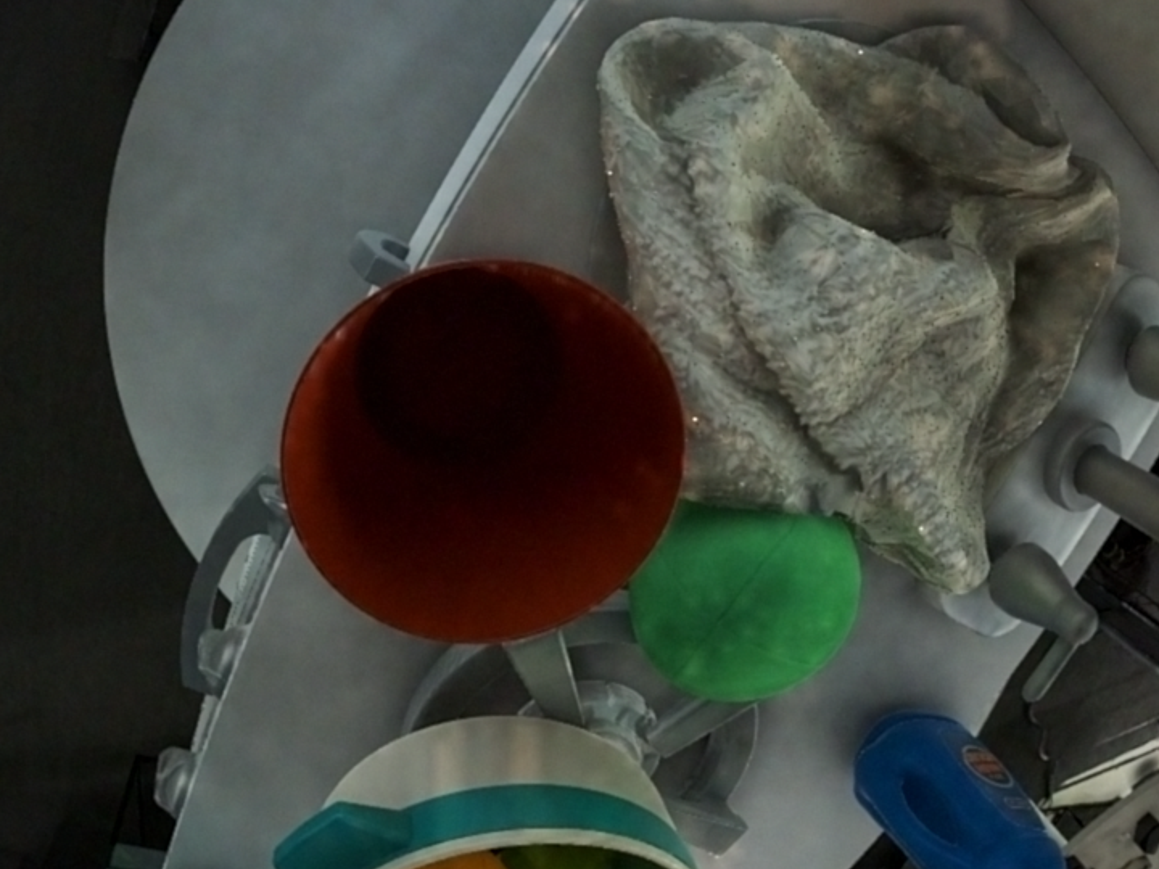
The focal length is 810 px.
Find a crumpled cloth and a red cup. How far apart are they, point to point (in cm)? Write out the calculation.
Crumpled cloth: pixel (926, 238), depth ≈ 22.0 cm
Red cup: pixel (437, 387), depth ≈ 21.8 cm
Difference in the image plane ≈ 15.1 cm
Depth difference = 22.0 - 21.8 = 0.2 cm
Distance = √(difference in the image plane² + depth difference²) = √(15.1² + 0.2²) = 15.1 cm
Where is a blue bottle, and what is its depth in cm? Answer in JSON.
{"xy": [955, 776], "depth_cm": 28.1}
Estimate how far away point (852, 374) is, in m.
0.199
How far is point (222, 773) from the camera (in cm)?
25.7
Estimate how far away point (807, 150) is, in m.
0.199
